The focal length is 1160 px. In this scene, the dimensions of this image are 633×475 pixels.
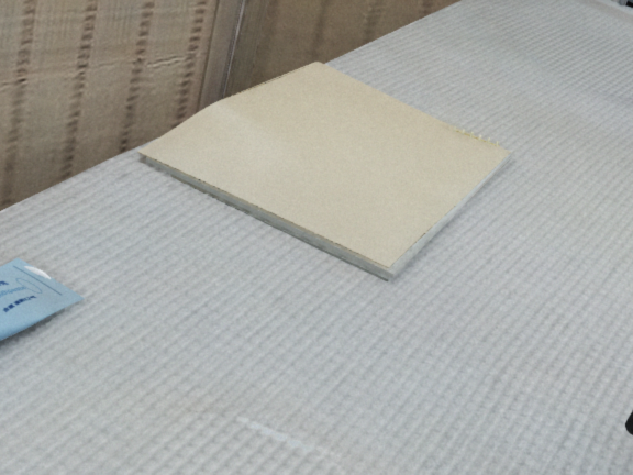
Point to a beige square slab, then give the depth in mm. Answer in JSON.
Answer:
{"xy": [373, 157], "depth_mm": 981}

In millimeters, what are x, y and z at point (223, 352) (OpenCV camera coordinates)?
(-57, 71, 718)

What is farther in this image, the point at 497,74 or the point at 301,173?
the point at 497,74

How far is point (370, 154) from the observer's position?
0.986 m

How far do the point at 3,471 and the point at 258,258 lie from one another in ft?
0.903

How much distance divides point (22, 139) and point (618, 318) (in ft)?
2.138

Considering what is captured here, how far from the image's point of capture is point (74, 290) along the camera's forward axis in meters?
0.735

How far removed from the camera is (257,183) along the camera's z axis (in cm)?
89.2

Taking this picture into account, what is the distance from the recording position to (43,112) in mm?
1211

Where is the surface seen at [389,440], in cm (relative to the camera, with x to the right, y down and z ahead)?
(4.3, 11.9, 68.4)

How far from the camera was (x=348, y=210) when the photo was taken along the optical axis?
35.04 inches

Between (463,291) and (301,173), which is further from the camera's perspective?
(301,173)

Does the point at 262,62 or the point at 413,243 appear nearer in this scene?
the point at 413,243

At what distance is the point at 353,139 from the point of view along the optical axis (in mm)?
1002

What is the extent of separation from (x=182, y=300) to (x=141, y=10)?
0.551m

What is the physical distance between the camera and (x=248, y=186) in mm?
884

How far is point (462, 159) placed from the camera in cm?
102.6

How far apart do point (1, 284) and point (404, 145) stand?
42.7 centimetres
